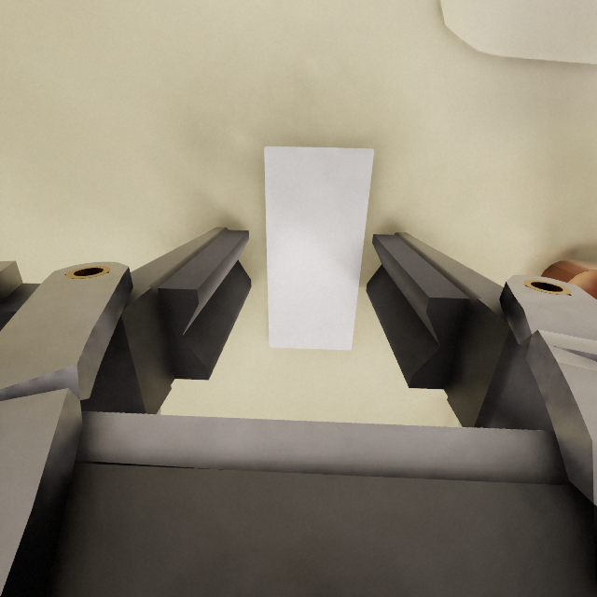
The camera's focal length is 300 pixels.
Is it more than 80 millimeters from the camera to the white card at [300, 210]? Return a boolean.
true
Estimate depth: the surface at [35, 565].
about 15 millimeters
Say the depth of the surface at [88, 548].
about 18 millimeters
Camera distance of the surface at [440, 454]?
about 25 millimeters
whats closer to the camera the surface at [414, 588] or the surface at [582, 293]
the surface at [414, 588]
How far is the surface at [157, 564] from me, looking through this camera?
about 17 millimeters
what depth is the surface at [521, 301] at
about 41 millimeters
